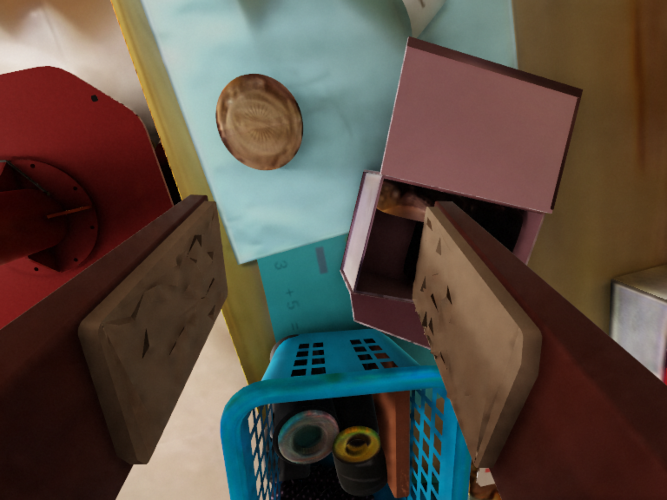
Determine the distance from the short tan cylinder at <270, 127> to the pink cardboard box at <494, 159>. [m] 0.17 meters.
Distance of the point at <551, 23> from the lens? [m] 0.30 meters.
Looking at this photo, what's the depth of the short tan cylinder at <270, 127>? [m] 0.24 meters.
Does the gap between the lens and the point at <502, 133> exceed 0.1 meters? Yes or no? Yes.
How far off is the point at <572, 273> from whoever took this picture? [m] 0.37 meters.
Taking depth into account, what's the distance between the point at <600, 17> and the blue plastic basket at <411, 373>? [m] 0.35 meters.
